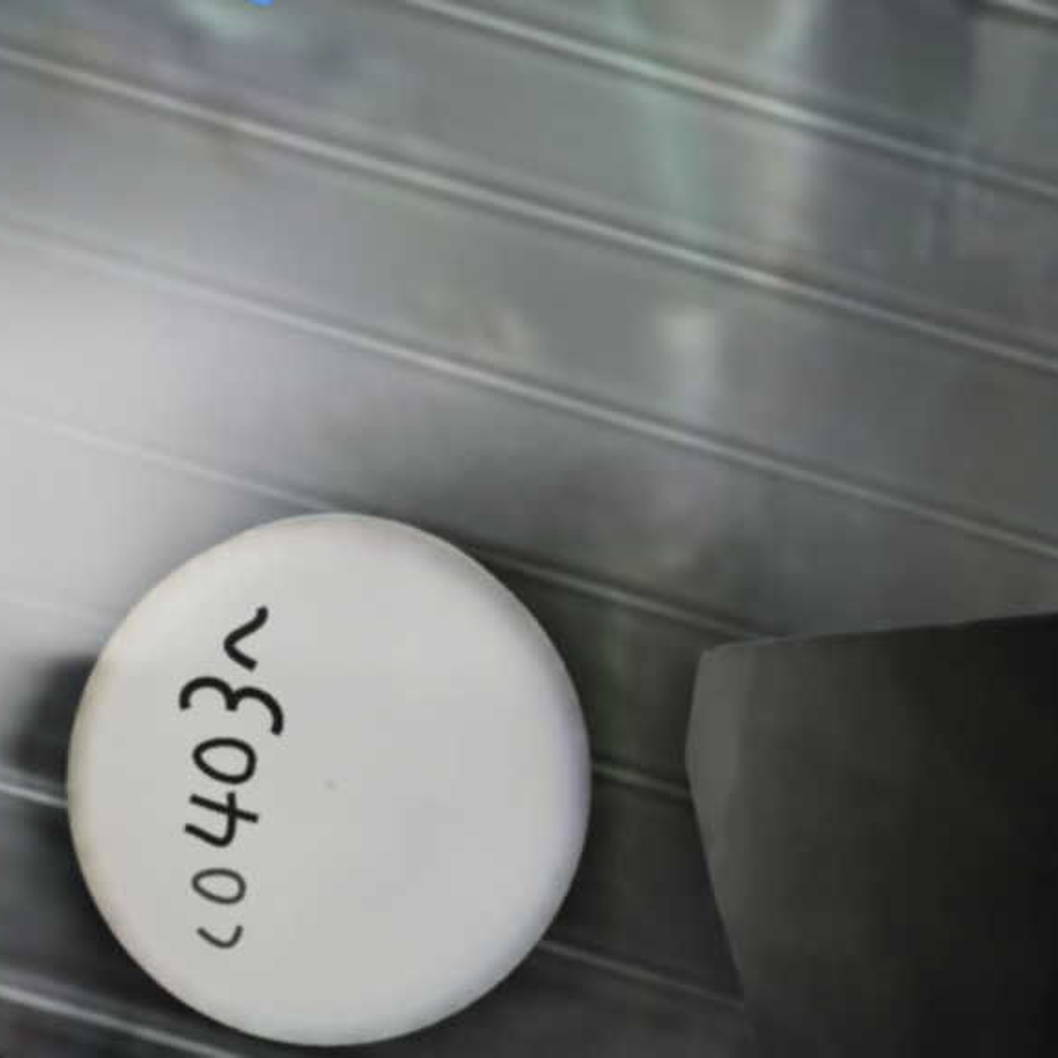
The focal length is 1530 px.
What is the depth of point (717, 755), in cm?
11.2
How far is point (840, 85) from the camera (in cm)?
13.8
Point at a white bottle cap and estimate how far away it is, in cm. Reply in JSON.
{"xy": [305, 884], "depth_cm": 11.1}
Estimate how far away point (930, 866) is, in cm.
7.2
